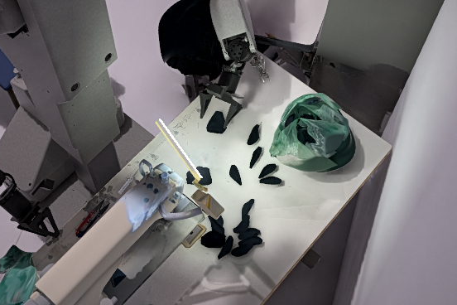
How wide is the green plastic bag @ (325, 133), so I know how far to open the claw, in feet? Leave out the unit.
0.7

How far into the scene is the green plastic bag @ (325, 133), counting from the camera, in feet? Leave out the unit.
6.0

